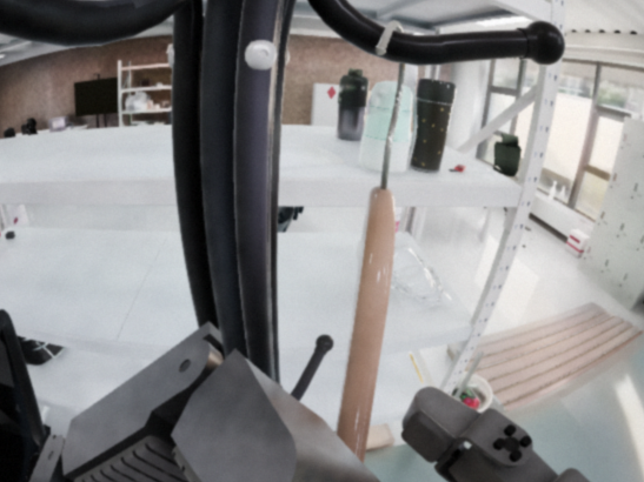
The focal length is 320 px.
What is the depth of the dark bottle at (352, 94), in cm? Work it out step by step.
True span ≈ 20.3 cm
Edges: (349, 141), (355, 69)
Span in pixels = sqrt((355 - 349)^2 + (141 - 69)^2) = 72 px
Depth = focal length * true span / span in pixels = 320 * 20.3 / 72 = 90.2 cm
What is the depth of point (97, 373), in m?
0.852
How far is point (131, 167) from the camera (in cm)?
52.7
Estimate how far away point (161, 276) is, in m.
0.880
